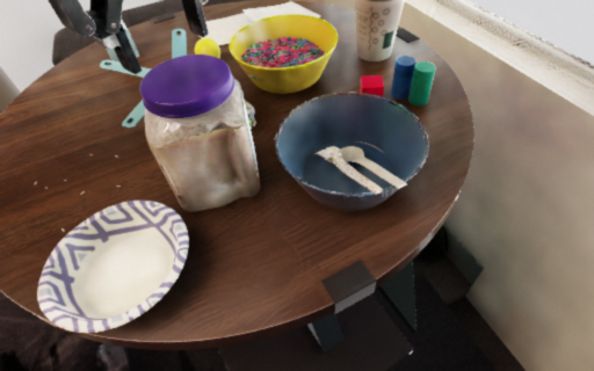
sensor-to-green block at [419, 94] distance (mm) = 532
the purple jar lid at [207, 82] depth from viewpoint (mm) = 353
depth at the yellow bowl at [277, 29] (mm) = 645
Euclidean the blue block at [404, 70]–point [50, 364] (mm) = 1636
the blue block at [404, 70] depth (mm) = 523
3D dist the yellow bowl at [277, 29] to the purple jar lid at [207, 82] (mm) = 346
